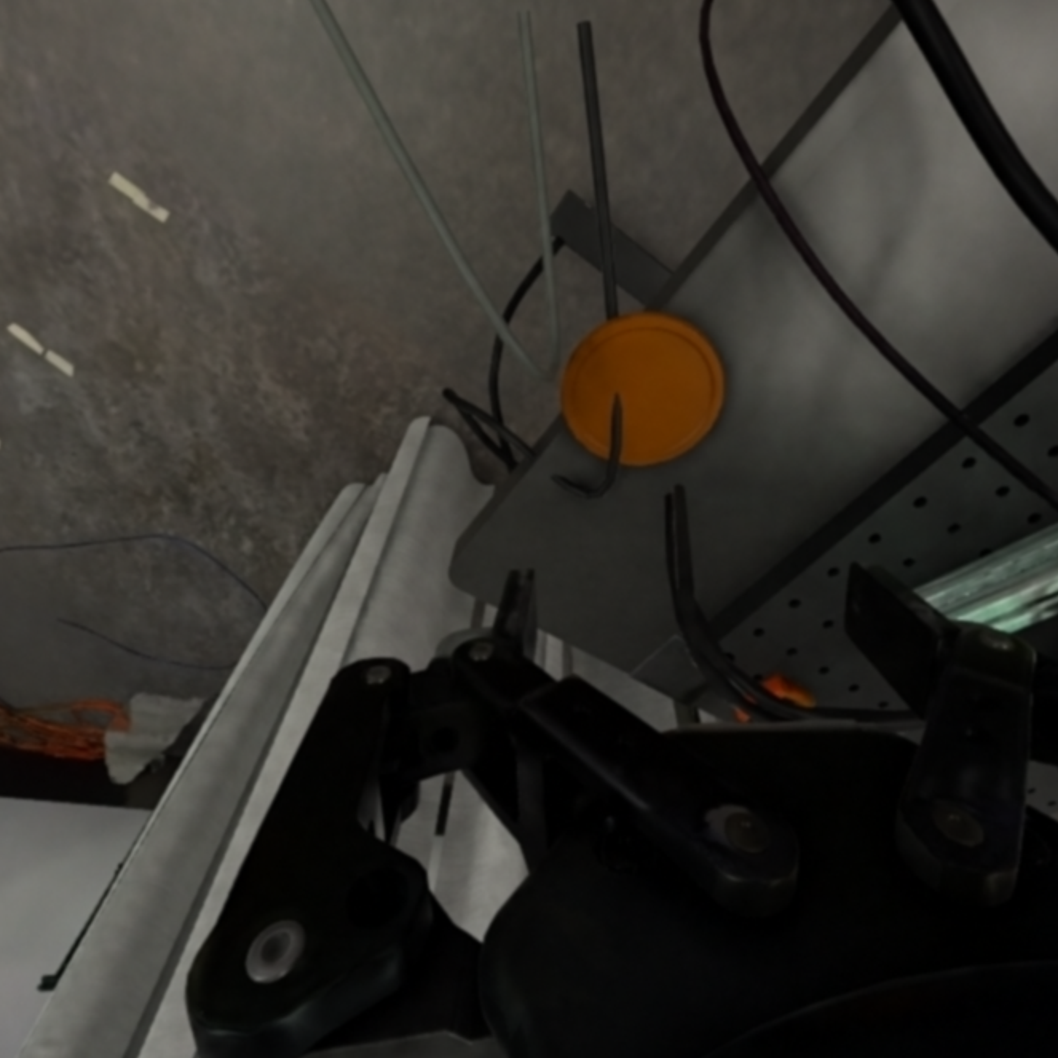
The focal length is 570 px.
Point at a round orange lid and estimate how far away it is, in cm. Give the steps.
Location: (656, 390)
Opposite edges: (560, 387), (724, 387)
Size in the image = 724 − 560 = 164 px
Real size ≈ 6.8 cm
Depth = focal length × real size ÷ size in the image = 570 × 6.8 ÷ 164 = 23.6 cm
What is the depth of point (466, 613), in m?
0.94
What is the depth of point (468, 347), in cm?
111.0
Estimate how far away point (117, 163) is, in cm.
94.6
